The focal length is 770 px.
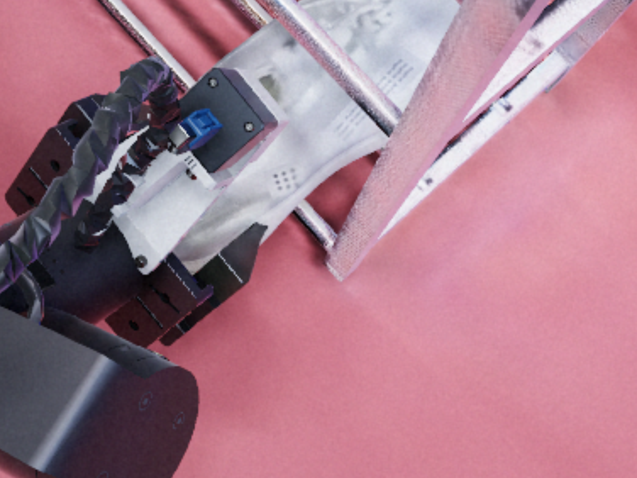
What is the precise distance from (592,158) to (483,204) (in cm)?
8.8

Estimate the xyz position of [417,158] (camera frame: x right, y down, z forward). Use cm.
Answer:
(3.8, -3.1, 29.1)

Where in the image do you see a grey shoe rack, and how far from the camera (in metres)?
(515, 26), 0.200 metres

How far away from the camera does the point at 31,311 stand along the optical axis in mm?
246

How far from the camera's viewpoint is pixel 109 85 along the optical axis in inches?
19.66

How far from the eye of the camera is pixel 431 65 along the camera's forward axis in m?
0.242

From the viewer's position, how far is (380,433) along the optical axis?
460mm

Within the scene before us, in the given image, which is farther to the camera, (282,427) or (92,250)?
(282,427)

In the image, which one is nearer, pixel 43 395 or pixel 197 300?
pixel 43 395

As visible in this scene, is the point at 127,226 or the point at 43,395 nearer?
the point at 43,395

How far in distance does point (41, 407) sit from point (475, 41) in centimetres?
16.2

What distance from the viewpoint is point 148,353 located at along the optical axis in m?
0.258

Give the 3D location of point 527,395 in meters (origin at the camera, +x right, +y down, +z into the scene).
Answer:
(0.131, 0.098, 0.478)

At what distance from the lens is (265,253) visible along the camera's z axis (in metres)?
0.481

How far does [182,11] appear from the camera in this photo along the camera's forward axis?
0.521m

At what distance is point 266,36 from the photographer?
41.8 cm

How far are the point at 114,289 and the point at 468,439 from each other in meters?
0.246

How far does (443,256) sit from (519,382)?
9.2 cm
